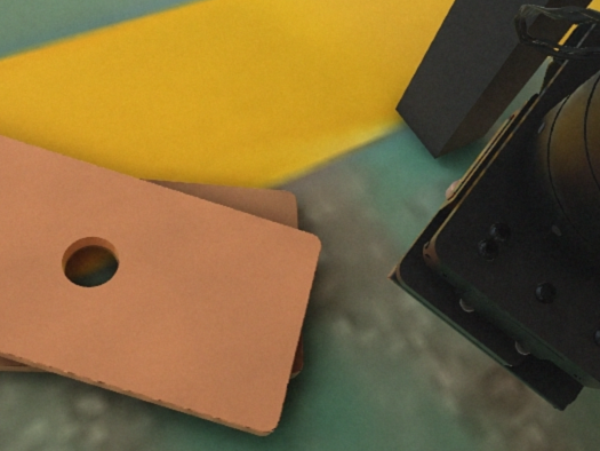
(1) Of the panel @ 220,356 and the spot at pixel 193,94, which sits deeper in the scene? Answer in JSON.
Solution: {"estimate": "spot at pixel 193,94"}
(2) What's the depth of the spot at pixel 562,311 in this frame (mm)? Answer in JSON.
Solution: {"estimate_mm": 162}
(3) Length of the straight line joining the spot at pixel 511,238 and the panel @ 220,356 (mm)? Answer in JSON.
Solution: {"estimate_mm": 143}
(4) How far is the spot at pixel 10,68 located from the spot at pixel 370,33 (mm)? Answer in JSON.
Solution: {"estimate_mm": 232}
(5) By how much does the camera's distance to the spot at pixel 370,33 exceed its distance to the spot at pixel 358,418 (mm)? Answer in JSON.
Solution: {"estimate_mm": 129}
